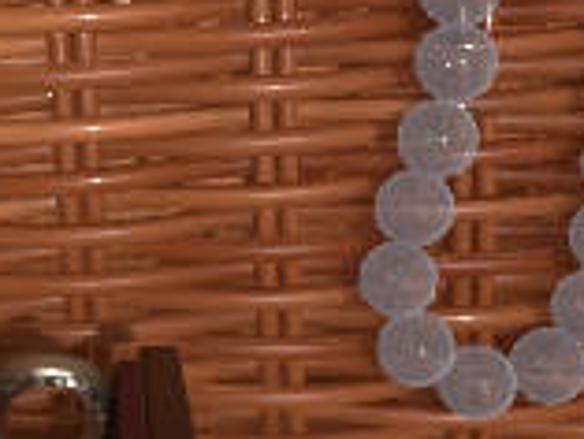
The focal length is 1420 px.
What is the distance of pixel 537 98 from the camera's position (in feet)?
0.497

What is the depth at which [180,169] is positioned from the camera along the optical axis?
0.149 m

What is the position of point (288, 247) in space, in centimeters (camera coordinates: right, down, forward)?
(-0.1, 0.3, 15.1)

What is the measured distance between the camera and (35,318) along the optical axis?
0.156 metres

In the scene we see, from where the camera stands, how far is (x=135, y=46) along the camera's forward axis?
5.75 inches

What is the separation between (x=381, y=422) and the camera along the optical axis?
6.29 inches

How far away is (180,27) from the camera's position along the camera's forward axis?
0.478 ft

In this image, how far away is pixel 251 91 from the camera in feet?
0.479

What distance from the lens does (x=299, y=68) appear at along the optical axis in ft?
0.502

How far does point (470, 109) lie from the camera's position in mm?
150
